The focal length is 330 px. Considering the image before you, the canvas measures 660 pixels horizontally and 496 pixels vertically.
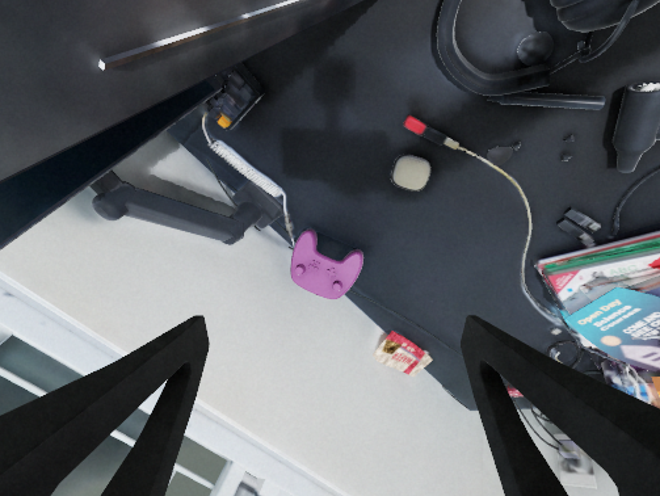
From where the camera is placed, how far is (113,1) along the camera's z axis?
0.221 ft

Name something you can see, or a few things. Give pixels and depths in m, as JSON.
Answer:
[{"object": "teal flyer", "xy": [610, 328], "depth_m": 0.502}, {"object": "white book", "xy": [568, 277], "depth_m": 0.502}]

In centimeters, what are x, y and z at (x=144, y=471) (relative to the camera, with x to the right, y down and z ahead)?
(-4.6, 5.6, 8.8)

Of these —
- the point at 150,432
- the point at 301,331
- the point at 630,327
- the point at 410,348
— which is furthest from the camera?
the point at 410,348

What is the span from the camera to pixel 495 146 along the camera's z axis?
0.450 meters

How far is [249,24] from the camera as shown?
129mm

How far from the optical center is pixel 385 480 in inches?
28.30

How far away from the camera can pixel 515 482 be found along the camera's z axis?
0.086m

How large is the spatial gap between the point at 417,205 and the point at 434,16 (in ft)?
0.915

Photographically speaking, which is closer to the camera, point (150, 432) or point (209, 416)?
point (150, 432)

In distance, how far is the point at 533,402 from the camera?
0.252 ft

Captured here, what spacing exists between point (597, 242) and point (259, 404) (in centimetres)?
61.7

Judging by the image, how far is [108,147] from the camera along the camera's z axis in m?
0.382

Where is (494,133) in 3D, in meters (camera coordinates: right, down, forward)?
(0.232, -0.162, 0.439)

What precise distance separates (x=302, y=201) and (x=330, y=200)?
0.061 meters

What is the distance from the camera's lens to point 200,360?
11.1 cm

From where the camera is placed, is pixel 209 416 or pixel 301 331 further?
pixel 301 331

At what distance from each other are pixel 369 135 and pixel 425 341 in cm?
55.6
